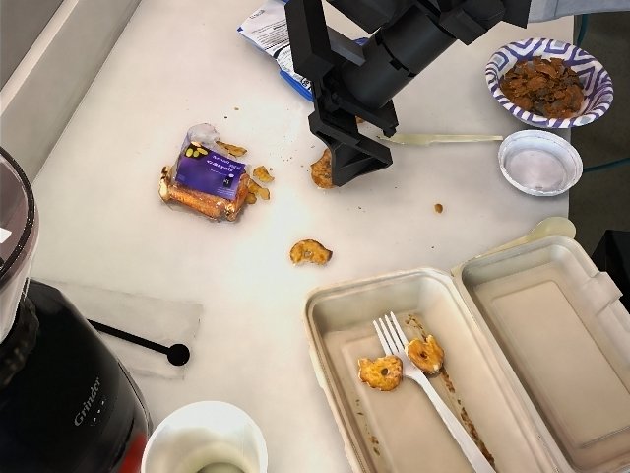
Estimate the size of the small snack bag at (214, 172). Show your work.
Physical size ≈ 8.2 cm
Edges: (174, 162), (248, 181)
Size in pixels = sqrt((248 - 174)^2 + (181 - 162)^2) = 76 px
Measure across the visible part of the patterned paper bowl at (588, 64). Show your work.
Physical size ≈ 15.0 cm
Edges: (487, 82), (612, 82)
Size in pixels = 612 - 487 = 125 px
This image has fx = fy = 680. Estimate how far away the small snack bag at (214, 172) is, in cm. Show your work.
Depth = focal length * physical size / size in pixels = 680 * 8.2 / 76 = 73.4 cm
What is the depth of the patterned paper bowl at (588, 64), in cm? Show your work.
Depth = focal length * physical size / size in pixels = 680 * 15.0 / 125 = 81.6 cm
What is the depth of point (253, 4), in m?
0.944
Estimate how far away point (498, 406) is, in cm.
59.8
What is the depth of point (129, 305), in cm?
67.5
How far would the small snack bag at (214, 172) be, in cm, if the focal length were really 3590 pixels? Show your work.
Depth = focal length * physical size / size in pixels = 3590 * 8.2 / 76 = 387.3 cm
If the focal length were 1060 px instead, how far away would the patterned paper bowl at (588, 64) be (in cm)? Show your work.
Depth = focal length * physical size / size in pixels = 1060 * 15.0 / 125 = 127.2 cm
